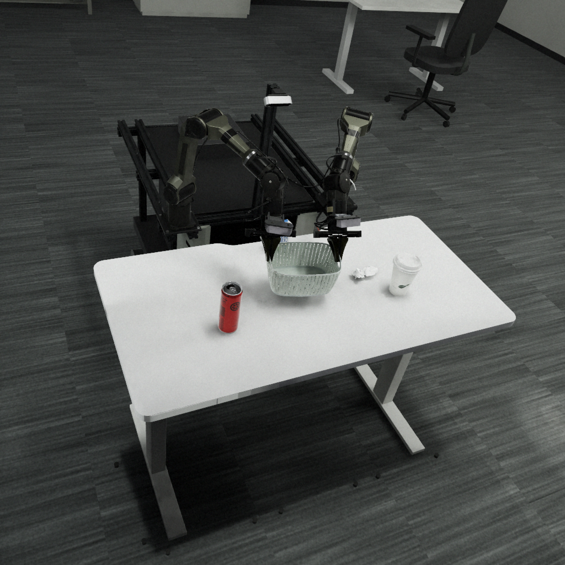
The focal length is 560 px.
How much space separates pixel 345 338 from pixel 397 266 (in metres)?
0.29

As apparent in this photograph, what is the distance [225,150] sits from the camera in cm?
229.8

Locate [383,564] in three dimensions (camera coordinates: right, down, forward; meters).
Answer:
(0.340, 0.948, 1.893)

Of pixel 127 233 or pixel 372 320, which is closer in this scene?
pixel 372 320

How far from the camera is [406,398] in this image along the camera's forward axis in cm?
245.5

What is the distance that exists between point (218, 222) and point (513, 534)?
1556 mm

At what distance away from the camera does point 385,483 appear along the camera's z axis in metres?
2.13

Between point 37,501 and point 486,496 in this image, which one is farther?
point 486,496

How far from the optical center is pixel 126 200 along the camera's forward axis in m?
3.28

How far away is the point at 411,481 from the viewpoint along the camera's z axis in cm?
214.9

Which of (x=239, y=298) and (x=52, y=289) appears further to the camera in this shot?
(x=52, y=289)

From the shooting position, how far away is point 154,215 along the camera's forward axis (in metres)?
2.78

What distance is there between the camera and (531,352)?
9.174ft

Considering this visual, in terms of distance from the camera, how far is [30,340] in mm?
2398

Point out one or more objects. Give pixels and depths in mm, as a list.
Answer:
- red drink can [228,316]: 1518 mm
- white cup [403,267]: 1714 mm
- green basket [311,283]: 1618 mm

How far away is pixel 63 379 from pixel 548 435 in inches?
80.45

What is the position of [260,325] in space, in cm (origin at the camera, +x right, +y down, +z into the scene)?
(-6.4, 12.4, 160.9)

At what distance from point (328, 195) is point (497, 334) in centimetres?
162.2
